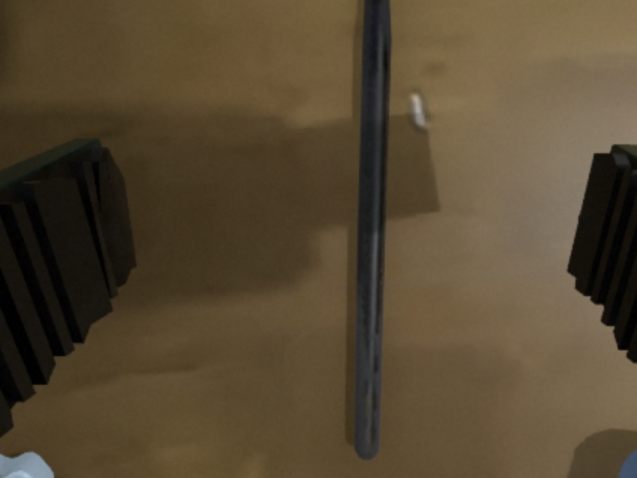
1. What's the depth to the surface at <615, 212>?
6 centimeters.
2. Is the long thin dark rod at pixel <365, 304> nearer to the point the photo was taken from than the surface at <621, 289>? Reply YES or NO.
NO.
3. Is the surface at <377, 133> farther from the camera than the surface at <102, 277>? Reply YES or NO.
YES.
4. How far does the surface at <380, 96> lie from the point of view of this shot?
11 centimeters.
